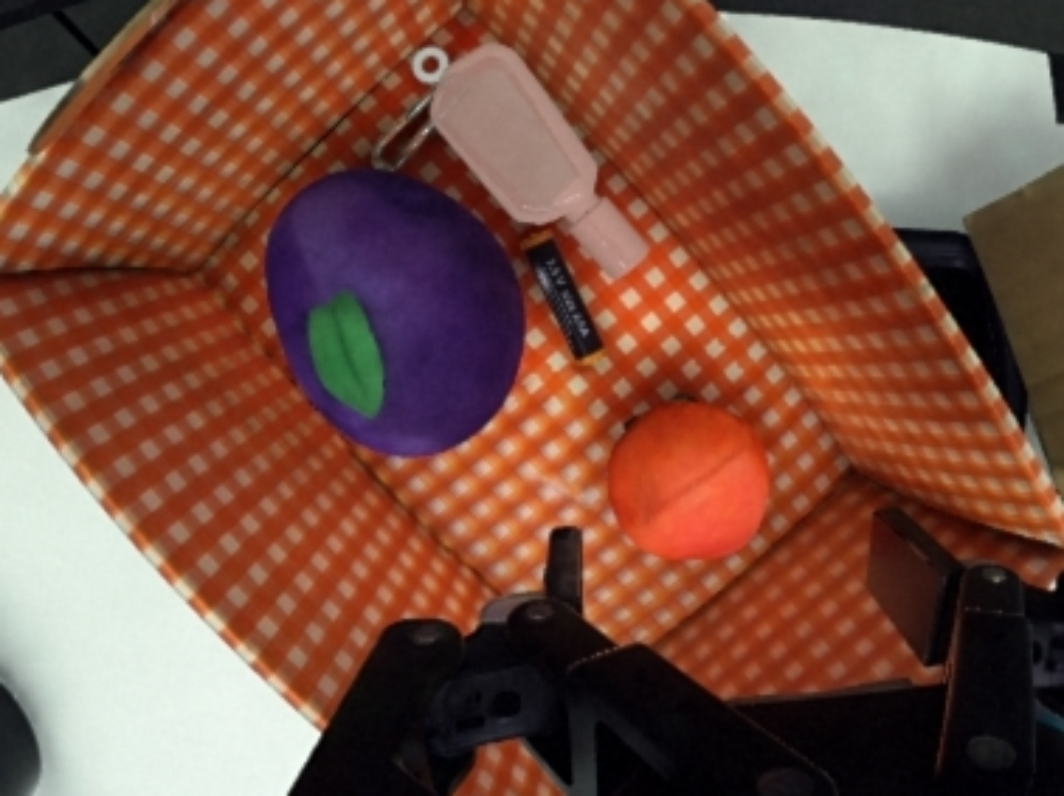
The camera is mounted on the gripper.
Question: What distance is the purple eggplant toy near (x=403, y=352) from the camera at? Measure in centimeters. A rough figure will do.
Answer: 17

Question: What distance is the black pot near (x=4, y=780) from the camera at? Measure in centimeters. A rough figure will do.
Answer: 25

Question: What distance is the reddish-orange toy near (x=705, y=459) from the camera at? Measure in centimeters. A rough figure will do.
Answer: 20

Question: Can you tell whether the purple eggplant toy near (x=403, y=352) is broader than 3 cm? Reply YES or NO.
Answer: YES.

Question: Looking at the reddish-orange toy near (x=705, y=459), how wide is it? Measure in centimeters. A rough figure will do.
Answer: 5

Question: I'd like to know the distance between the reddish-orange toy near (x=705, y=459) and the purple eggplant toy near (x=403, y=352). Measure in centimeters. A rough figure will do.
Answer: 9

